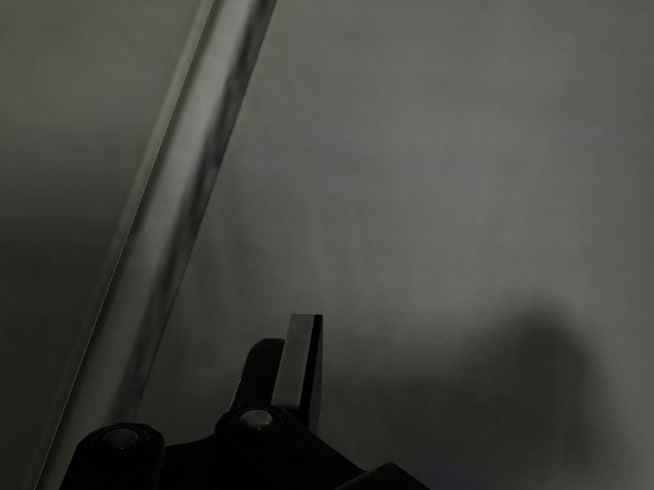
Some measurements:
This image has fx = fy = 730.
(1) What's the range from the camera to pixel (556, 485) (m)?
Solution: 0.193
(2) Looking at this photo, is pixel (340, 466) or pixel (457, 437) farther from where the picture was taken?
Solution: pixel (457, 437)
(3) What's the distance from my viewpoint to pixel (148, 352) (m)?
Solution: 0.272
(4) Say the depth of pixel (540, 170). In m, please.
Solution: 0.220
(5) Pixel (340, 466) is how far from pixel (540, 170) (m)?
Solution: 0.146
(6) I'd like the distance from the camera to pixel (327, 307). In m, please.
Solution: 0.230
